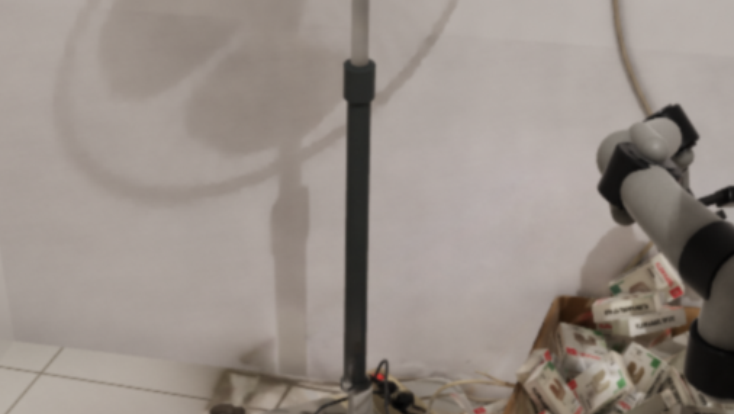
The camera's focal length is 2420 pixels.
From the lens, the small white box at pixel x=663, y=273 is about 3.52 m away.
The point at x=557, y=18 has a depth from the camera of 3.40 m.
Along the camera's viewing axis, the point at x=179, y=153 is 3.72 m out.
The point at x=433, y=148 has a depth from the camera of 3.57 m.
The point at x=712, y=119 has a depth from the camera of 3.40 m.
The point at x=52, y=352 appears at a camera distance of 3.97 m.
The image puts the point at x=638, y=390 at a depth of 3.40 m.
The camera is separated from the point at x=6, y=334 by 4.01 m.
